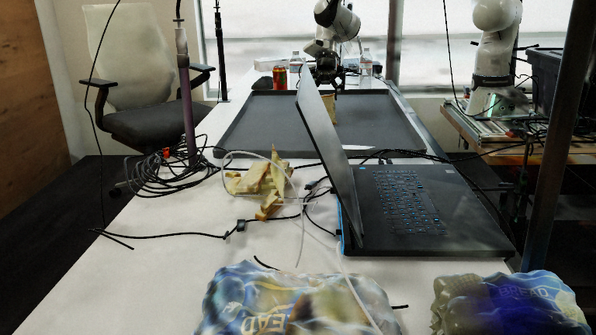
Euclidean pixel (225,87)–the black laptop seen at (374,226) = 1.25 metres
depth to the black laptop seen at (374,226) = 0.84 metres
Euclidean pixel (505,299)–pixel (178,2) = 0.92 metres
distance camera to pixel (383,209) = 0.90 metres
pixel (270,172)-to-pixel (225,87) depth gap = 0.85 metres
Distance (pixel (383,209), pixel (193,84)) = 2.08 metres
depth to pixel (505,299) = 0.52 metres
